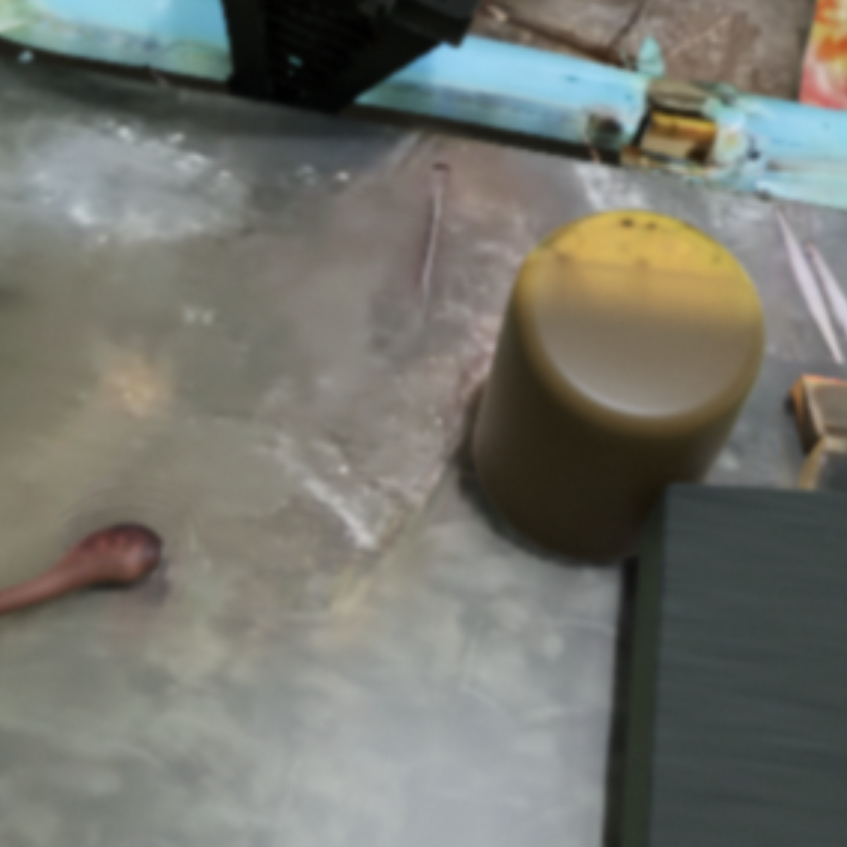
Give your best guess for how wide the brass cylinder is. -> around 5.5 centimetres
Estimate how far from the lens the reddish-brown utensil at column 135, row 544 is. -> around 35.1 centimetres
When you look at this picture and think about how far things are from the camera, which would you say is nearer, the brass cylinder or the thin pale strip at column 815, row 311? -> the brass cylinder
